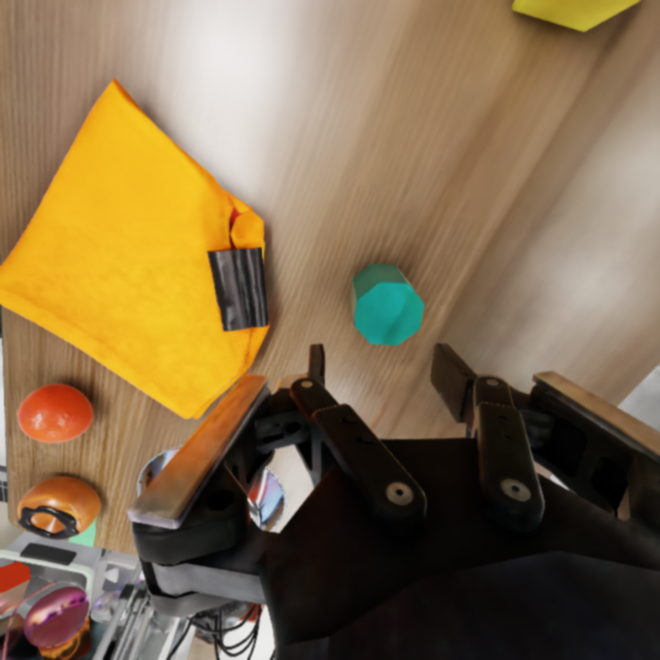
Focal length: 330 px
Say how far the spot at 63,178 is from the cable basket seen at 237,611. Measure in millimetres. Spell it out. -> one thousand five hundred twenty millimetres
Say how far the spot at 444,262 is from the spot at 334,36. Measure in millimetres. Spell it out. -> one hundred thirty-three millimetres
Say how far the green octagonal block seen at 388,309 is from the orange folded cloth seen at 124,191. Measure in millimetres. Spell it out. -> one hundred fifty-three millimetres
